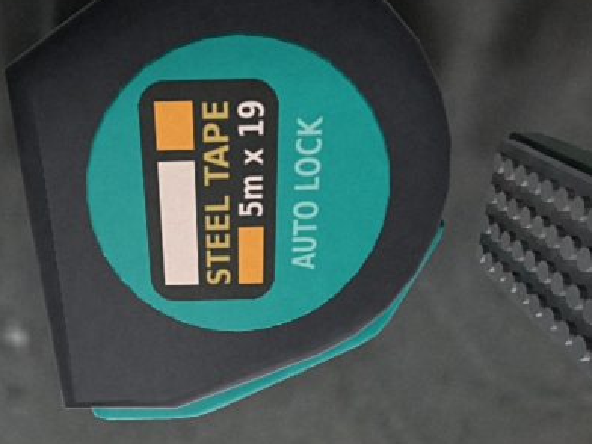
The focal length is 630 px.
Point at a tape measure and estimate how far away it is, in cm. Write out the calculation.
Position in the image: (207, 121)
Edge pixels: (25, 193), (434, 76)
Size in pixels = √((434 - 25)² + (193 - 76)²) = 425 px
Actual size ≈ 6.6 cm
Distance from the camera = focal length · actual size / size in pixels = 630 · 6.6 / 425 = 9.8 cm
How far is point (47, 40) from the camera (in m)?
0.09
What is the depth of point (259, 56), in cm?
9.2
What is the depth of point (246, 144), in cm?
9.7
